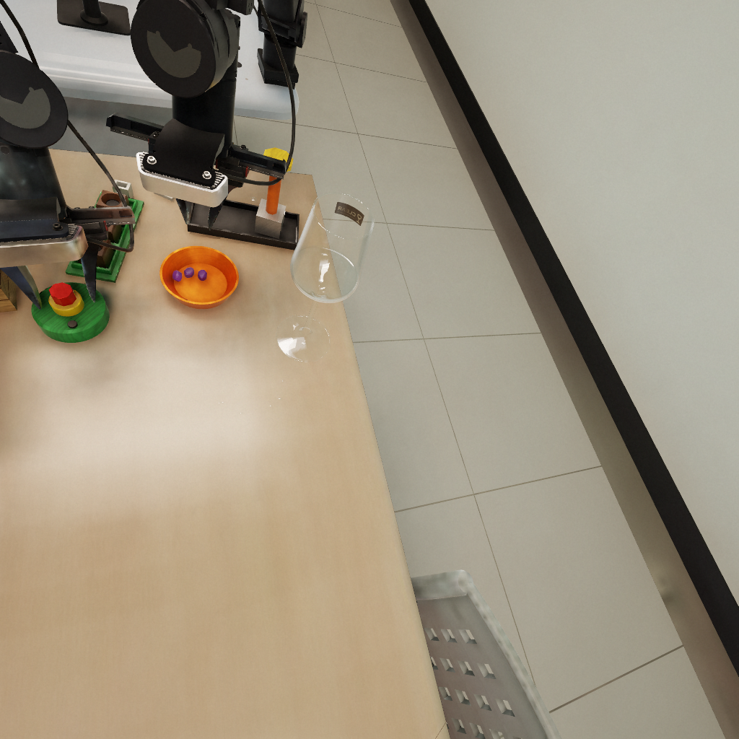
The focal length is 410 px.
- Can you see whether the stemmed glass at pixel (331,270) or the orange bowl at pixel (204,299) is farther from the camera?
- My answer is the orange bowl.
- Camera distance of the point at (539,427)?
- Close to 1.576 m.
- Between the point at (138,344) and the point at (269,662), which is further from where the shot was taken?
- The point at (138,344) is deeper.
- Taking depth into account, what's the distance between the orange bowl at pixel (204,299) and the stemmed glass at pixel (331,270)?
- About 0.233 m, straight-line.
